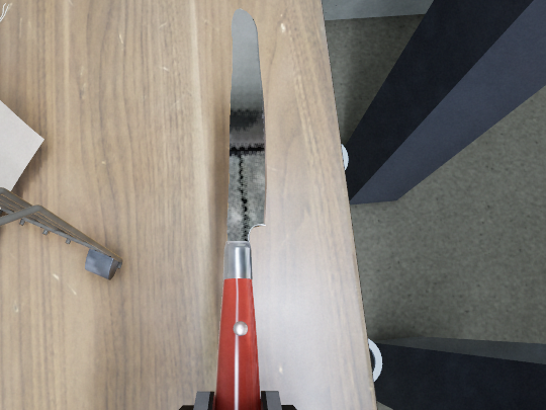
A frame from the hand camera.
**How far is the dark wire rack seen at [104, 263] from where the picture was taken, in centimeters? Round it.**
32 centimeters

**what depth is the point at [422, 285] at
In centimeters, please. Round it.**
124 centimeters

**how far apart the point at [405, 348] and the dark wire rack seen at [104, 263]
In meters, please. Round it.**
0.75 meters

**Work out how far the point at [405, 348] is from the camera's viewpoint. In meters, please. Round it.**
0.92 meters

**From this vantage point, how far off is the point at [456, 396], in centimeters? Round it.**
72 centimeters

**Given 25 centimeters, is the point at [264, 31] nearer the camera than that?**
nope

